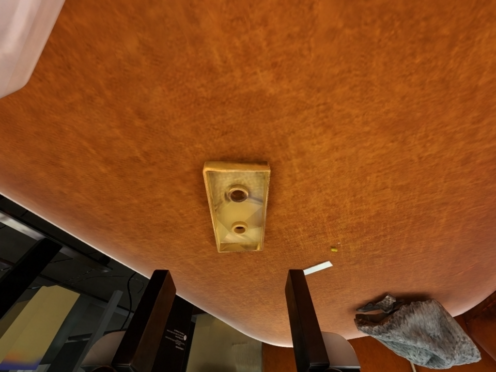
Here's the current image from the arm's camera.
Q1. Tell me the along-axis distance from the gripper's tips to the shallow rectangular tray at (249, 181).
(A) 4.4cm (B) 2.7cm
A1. A

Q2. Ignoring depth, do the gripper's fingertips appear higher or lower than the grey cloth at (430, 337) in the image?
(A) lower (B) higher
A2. B

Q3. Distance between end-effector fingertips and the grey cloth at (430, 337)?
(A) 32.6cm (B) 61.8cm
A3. A

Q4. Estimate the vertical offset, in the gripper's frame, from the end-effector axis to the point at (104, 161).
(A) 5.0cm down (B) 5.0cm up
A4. B

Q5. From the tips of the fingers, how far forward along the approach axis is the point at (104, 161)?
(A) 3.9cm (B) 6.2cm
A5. A

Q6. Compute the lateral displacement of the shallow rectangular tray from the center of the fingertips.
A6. 1.0cm to the right

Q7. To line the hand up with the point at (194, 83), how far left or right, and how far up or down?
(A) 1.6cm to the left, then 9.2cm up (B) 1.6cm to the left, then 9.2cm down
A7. A

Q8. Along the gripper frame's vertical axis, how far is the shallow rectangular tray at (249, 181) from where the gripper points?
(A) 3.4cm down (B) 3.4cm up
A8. B

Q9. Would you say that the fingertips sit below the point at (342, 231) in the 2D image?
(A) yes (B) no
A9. A

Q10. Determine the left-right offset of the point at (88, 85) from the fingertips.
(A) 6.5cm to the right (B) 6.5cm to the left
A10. B

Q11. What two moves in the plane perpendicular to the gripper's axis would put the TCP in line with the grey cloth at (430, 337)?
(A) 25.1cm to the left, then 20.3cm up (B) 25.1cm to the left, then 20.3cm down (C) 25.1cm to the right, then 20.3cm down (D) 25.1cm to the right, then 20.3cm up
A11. C

